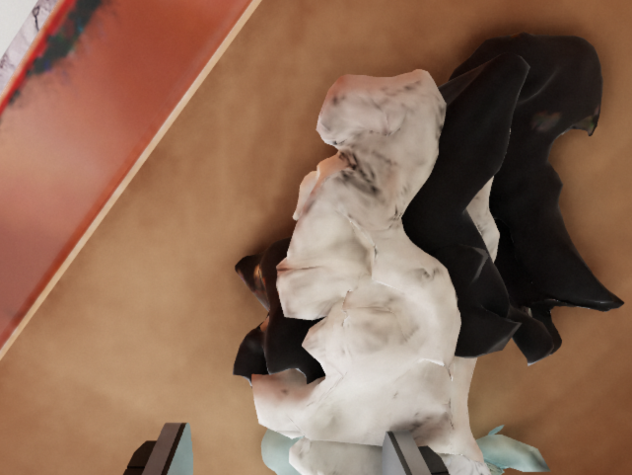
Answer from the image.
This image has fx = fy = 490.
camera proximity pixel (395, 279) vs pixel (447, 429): pixel (395, 279)
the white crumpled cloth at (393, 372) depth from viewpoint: 13.1cm
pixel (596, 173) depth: 18.1cm
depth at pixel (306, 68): 15.4cm
